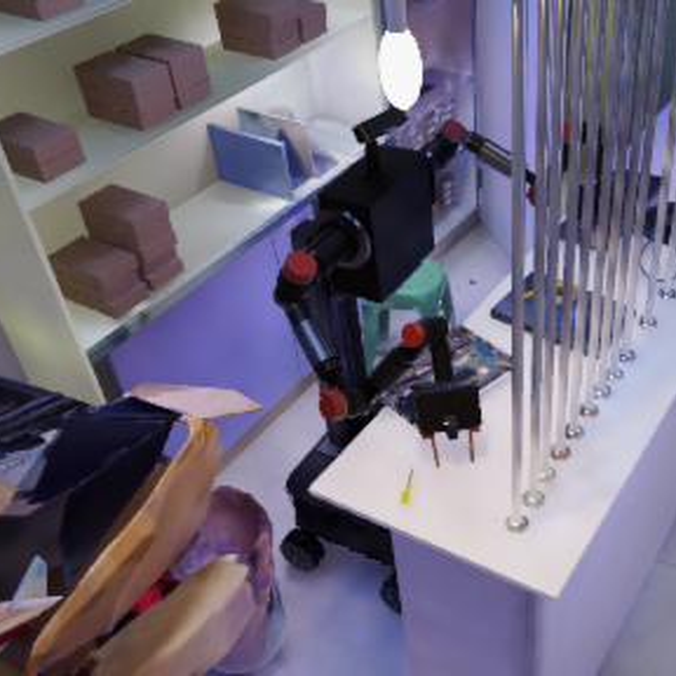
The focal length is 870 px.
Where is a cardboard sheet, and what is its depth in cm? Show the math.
Position in the image: (167, 646)
Edges: (158, 603), (209, 668)
Apparent size = √((209 − 158)² + (668 − 603)²) = 83 px
Physical size ≈ 21.5 cm
Distance = focal length × physical size / apparent size = 870 × 21.5 / 83 = 225.4 cm
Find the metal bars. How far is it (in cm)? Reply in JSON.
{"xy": [590, 409], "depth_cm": 207.5}
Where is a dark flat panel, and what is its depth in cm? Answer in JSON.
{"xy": [118, 407], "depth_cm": 221.7}
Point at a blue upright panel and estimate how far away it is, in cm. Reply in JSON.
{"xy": [268, 156], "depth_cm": 314.0}
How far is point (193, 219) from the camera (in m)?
3.15
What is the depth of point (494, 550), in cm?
178.8
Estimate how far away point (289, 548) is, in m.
2.93
